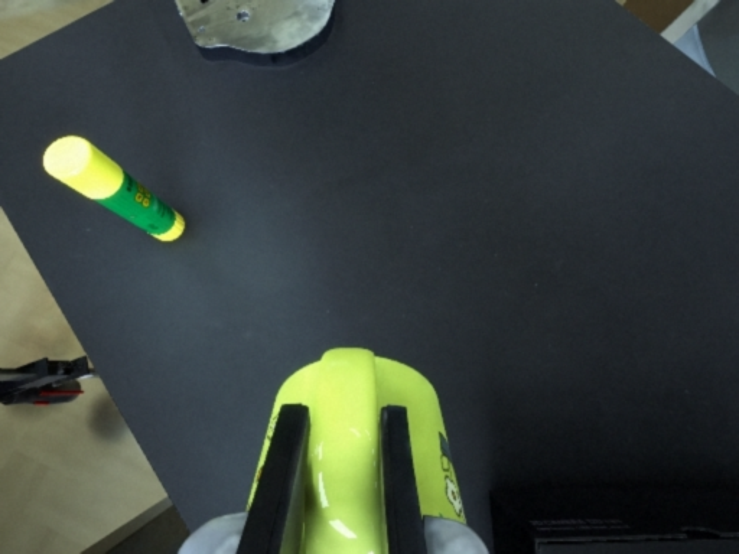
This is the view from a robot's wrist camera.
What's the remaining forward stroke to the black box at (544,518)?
Approximately 5.9 centimetres.
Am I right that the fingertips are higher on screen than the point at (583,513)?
Yes.
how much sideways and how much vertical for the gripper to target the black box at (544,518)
12.1 centimetres to the right and 15.9 centimetres down.
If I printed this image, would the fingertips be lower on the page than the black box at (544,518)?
No.
